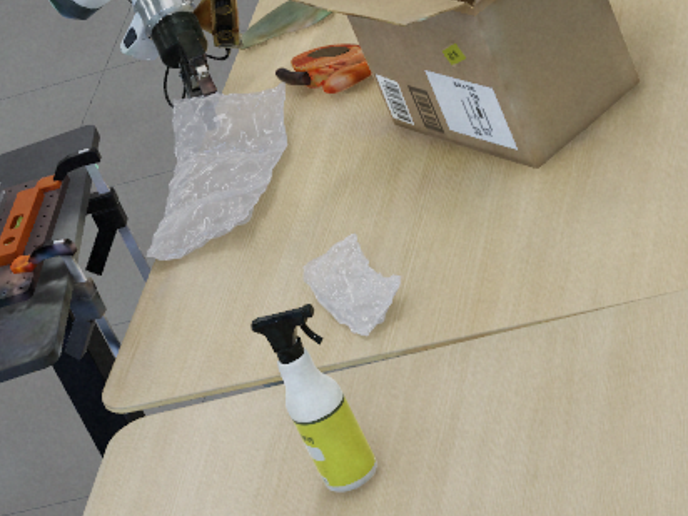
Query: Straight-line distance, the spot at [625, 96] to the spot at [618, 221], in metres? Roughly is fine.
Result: The straight-line distance between the spot at [625, 96] and the spot at [618, 221] is 0.3 metres.
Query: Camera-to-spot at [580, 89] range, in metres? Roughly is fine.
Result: Measured from the camera, the spot at [580, 89] is 3.9 metres away.
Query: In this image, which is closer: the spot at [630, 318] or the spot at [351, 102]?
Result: Depth-wise, of the spot at [630, 318] and the spot at [351, 102], the nearer is the spot at [630, 318].
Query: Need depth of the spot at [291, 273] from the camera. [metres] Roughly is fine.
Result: Seen from the camera, the spot at [291, 273] lies at a depth of 3.9 metres.
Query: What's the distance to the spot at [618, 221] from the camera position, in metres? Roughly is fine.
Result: The photo places the spot at [618, 221] at a depth of 3.7 metres.
